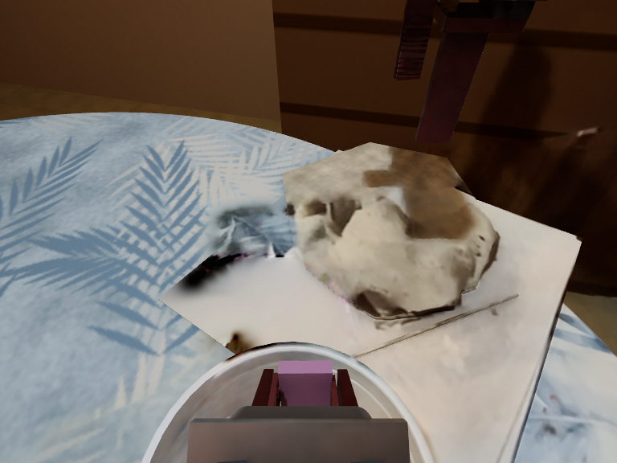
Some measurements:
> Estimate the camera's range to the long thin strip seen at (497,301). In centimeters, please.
approximately 31.2 cm
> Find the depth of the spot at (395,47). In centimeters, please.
approximately 77.6 cm
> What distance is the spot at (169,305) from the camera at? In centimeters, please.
approximately 31.8 cm
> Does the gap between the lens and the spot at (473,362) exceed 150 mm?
yes
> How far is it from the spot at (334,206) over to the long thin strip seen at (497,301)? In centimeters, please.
approximately 17.8 cm
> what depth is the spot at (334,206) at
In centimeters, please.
approximately 38.3 cm
